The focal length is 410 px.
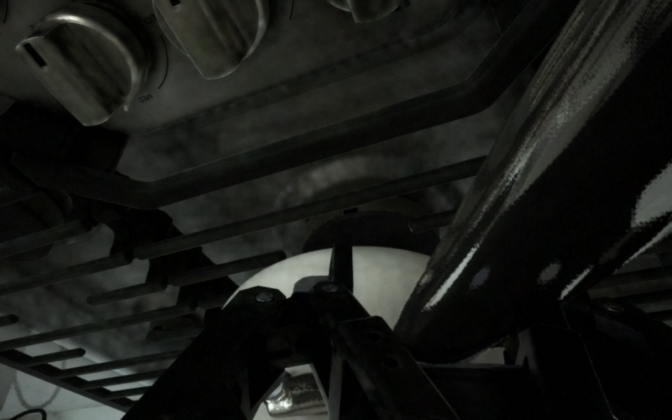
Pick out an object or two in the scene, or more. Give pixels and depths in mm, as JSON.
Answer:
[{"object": "hob grate", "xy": [523, 37], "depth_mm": 155}]

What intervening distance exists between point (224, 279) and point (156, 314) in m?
0.058

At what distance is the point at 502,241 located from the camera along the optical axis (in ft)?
0.154

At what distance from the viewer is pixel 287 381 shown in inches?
6.88

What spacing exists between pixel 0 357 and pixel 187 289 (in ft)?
0.728

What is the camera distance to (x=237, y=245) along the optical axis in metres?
0.361

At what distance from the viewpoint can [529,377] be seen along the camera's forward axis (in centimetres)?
9.4

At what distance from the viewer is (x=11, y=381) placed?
56.8 cm

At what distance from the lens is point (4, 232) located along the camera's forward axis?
29.6 centimetres

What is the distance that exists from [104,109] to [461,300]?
16.7cm

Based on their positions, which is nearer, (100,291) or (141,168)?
(141,168)

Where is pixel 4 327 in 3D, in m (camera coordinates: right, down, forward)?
(-0.358, 0.127, 0.444)

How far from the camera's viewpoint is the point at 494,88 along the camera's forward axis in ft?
0.562

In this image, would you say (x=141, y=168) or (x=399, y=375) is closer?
(x=399, y=375)

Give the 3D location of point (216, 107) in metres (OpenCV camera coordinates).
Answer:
(-0.062, -0.053, 0.213)

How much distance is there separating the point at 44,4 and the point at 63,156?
0.076 metres

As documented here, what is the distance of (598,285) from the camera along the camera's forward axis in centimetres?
28.5

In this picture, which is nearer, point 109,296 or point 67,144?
point 67,144
